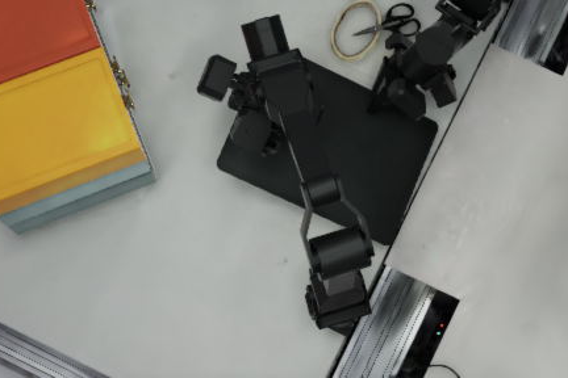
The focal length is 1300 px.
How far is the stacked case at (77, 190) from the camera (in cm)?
193.8
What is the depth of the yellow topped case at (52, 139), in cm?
189.1
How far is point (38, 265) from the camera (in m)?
2.057
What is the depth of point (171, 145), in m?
2.099
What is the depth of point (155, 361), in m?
2.026
